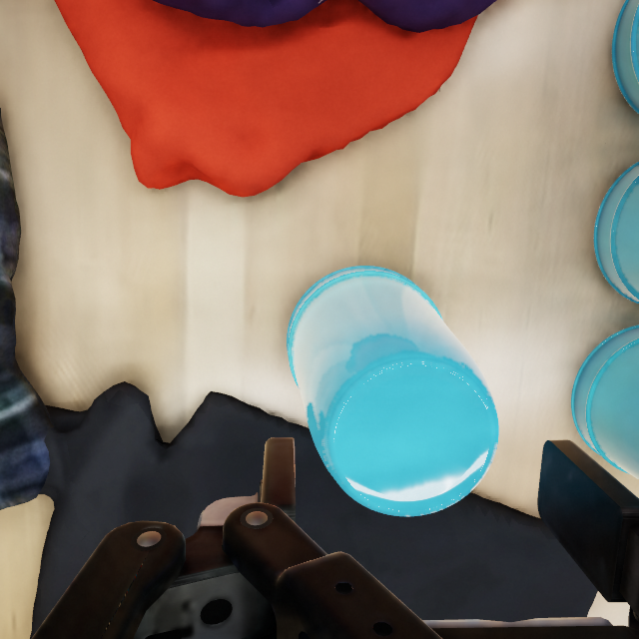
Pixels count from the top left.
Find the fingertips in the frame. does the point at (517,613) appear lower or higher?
Lower.
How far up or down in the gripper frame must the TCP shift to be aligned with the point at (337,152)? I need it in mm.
87 up
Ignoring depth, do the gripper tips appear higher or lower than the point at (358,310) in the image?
Lower.
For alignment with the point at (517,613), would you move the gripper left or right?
right
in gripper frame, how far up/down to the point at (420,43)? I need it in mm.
130 up
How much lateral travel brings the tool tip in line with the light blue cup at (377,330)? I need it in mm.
6 left
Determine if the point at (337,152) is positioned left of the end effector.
Yes.
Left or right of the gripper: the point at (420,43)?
right
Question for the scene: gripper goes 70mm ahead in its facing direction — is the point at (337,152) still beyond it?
Yes.
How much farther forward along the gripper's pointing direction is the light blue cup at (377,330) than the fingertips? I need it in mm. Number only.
32
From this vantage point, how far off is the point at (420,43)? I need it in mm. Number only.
253
